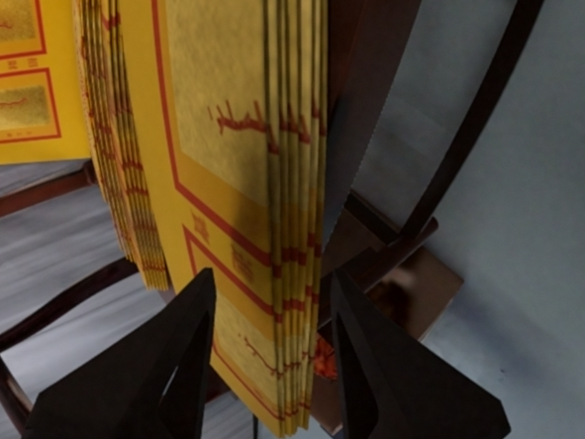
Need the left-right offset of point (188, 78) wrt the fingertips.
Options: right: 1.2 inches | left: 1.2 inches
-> left: 1.2 inches
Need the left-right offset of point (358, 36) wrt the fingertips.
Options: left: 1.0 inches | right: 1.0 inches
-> right: 1.0 inches
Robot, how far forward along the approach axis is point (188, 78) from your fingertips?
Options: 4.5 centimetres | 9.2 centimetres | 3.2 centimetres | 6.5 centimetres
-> 3.2 centimetres
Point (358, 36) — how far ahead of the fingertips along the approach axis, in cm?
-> 1.1 centimetres
